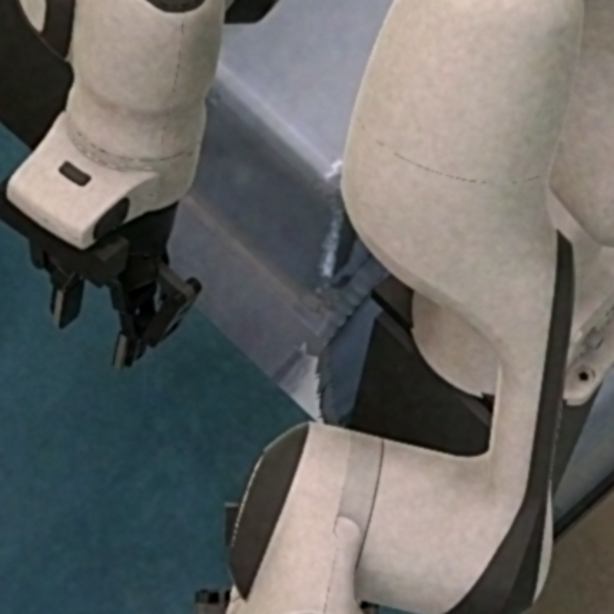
Operator: From the camera, how far is the spot at (x=367, y=337)?
Robot: 7.1 ft
Operator: From the camera, how far is the spot at (x=337, y=600)?
Robot: 4.5 ft
Operator: From the camera, how far is the spot at (x=216, y=76)?
Robot: 6.5 ft
Operator: From the camera, how far is the spot at (x=191, y=6)?
Robot: 4.7 ft
Operator: From the camera, how far is the spot at (x=302, y=508)?
Robot: 4.5 ft
